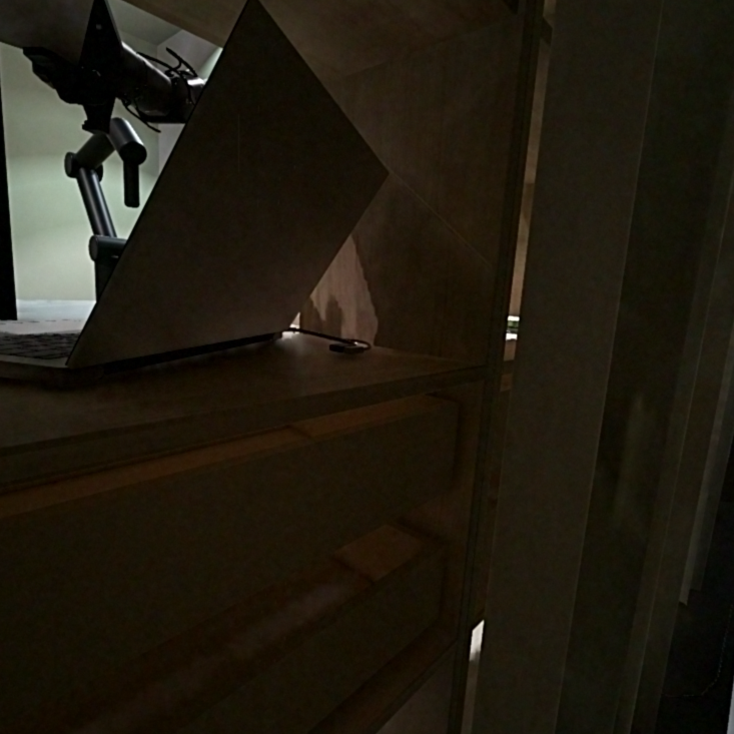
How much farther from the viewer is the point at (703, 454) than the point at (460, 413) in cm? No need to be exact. About 29 centimeters.
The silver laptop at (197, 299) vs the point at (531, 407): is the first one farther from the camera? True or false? True.
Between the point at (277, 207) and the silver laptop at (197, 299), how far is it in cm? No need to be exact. About 9 centimeters.
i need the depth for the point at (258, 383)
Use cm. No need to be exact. About 32 centimeters.
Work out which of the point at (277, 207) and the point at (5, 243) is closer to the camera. The point at (277, 207).
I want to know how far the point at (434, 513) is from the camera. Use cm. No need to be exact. About 54 centimeters.
